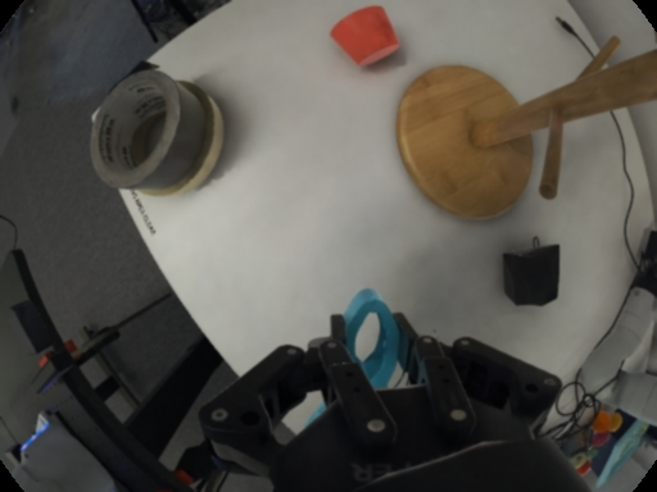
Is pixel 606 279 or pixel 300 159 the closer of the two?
pixel 300 159

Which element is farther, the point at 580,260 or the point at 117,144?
the point at 580,260

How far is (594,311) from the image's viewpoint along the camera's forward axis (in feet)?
0.897

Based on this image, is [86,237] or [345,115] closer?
[345,115]

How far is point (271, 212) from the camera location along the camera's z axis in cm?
24.5

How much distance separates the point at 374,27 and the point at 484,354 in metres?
0.244

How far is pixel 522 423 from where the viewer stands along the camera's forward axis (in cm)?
5.8

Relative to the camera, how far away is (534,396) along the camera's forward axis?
66 mm

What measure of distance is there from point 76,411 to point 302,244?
0.375 metres

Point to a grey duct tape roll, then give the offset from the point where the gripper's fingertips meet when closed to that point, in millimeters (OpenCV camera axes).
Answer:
(109, 119), offset (-217, -164, 0)

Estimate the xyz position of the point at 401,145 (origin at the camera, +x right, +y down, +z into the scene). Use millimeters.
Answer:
(66, -92, 228)

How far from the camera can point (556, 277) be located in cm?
20.9

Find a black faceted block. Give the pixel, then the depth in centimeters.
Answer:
(534, 274), 20.8 centimeters

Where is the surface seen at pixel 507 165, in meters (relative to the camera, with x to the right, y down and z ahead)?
(0.184, -0.083, 0.227)

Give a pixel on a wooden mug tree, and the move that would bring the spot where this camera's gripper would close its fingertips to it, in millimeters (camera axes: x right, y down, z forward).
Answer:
(461,118), offset (105, -176, 55)

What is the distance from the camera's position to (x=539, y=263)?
20.6 cm

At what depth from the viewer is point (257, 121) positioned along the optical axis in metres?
0.232

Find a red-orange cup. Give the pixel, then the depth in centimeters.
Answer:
(363, 28), 17.3 centimeters

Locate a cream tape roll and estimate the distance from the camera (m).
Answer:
[212,146], 0.213 m

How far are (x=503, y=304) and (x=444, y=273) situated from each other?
9.5 centimetres

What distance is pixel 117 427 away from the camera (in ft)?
0.701

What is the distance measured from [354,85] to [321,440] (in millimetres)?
268
